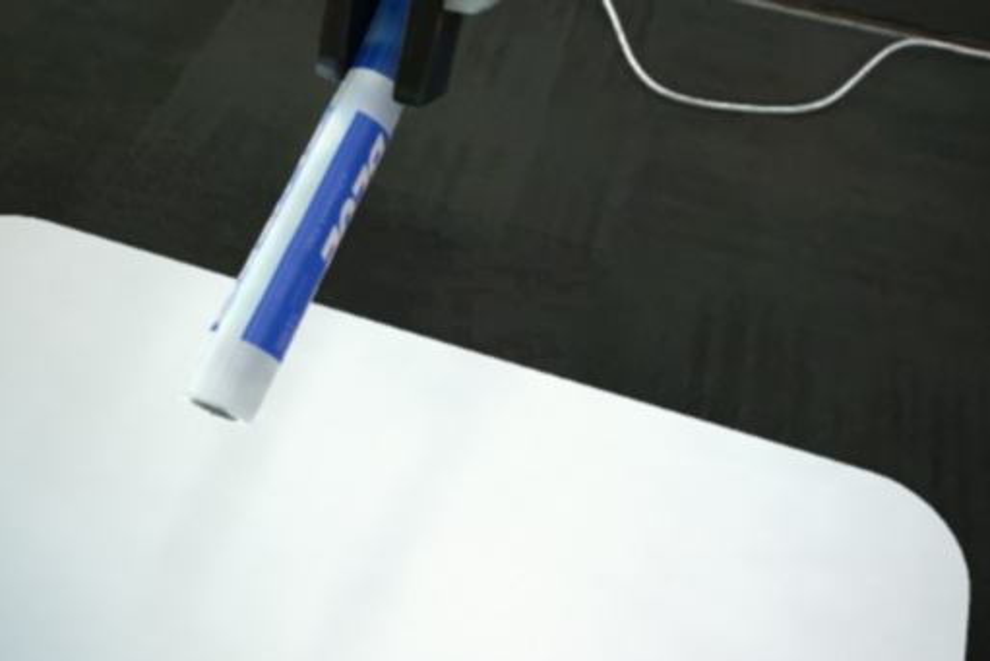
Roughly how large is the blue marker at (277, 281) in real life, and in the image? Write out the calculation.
Actual span ~ 9.3 cm
Endpoints: (211, 414), (381, 74)
Apparent span = sqrt((381 - 211)**2 + (414 - 74)**2) = 380 px
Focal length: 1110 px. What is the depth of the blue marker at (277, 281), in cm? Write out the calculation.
Distance = focal length * actual span / apparent span = 1110 * 9.3 / 380 = 27.2 cm
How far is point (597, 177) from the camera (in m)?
1.43
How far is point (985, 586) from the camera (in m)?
1.12
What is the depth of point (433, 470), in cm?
39.6
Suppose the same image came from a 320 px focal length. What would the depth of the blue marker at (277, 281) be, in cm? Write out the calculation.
Distance = focal length * actual span / apparent span = 320 * 9.3 / 380 = 7.8 cm
